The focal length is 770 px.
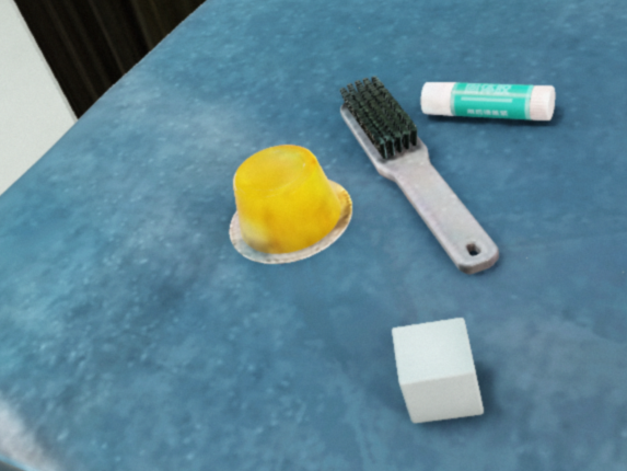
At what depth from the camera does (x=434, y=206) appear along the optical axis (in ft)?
1.631

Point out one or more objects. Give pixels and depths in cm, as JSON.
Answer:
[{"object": "pale cube", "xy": [421, 351], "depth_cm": 38.1}]

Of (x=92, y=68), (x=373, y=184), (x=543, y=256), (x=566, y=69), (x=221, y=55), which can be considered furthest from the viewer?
(x=92, y=68)

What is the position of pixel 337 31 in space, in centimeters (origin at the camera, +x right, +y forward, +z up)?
(2.2, 72.1, 19.0)

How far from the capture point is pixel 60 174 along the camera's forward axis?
65.2 cm

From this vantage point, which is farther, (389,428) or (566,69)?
(566,69)

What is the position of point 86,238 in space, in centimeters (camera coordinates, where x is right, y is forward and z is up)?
(-17.0, 57.7, -0.2)

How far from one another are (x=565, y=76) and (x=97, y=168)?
0.382 metres

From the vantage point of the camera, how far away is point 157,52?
30.66 inches

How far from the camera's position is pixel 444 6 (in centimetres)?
70.7

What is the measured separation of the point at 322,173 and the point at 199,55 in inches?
11.78

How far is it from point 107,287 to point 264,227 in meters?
0.121

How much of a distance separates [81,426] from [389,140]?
0.897 feet

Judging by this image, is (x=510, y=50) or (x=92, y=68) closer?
(x=510, y=50)

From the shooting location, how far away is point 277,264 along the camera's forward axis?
506mm

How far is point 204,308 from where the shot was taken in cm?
49.2

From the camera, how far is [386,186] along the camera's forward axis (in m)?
0.538

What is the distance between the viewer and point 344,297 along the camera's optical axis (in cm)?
47.0
